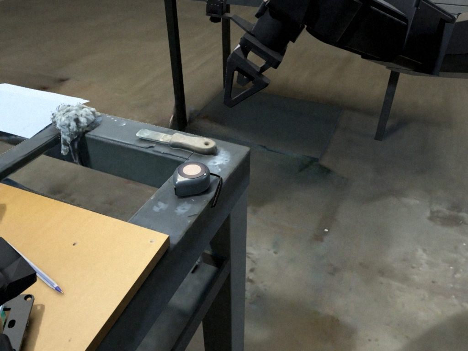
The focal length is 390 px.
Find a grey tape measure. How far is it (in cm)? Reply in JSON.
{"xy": [190, 176], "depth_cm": 68.0}
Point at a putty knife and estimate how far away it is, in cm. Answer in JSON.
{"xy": [175, 142], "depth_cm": 80.6}
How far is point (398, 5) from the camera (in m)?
0.613
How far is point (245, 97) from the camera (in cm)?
57.9
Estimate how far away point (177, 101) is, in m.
2.545
